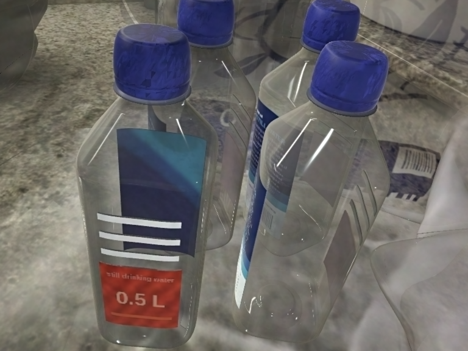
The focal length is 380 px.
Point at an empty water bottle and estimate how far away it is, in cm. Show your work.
Location: (159, 240)
Edges: (81, 208), (209, 220)
Apparent span = √((209 − 81)² + (220 − 208)²) = 129 px
True span ≈ 5.7 cm
Distance = focal length × true span ÷ apparent span = 380 × 5.7 ÷ 129 = 16.8 cm
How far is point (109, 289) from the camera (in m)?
0.20
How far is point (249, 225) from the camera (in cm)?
20.6
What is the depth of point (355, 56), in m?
0.15
